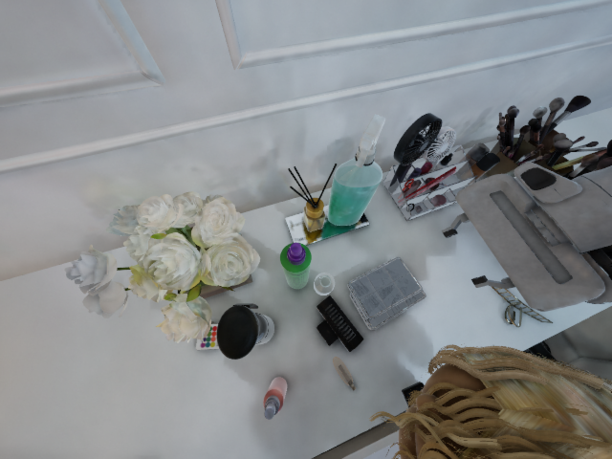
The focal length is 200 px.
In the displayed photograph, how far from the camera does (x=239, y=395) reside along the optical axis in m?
0.352

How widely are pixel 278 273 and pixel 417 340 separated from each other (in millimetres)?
304

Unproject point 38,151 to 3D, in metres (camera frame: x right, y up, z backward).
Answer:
(-0.471, 0.137, -0.356)

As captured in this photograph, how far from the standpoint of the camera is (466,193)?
13.24 inches

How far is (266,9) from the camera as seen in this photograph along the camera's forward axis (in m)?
0.295

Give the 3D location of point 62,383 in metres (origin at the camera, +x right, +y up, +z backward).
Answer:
(-0.428, -0.272, -0.355)

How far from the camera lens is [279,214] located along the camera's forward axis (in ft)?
1.645

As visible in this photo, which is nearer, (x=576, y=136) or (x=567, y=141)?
(x=567, y=141)

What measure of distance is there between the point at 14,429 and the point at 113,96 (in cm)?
56.6

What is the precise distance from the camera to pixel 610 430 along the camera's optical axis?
109 mm

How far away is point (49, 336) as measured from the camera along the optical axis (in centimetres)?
38.6

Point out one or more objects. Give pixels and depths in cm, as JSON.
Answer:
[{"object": "black handheld fan", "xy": [408, 142], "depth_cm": 36.9}, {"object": "green bottle", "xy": [295, 280], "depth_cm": 34.2}, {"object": "potted white flowers", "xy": [183, 251], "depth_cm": 27.1}, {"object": "clear flat box", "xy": [391, 276], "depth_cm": 40.2}]

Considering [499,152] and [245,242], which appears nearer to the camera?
[245,242]

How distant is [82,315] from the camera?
1.317ft

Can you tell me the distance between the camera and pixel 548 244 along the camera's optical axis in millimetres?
268

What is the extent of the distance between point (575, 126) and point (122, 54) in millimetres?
1184

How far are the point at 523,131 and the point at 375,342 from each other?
55.8 centimetres

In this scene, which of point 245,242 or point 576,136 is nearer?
point 245,242
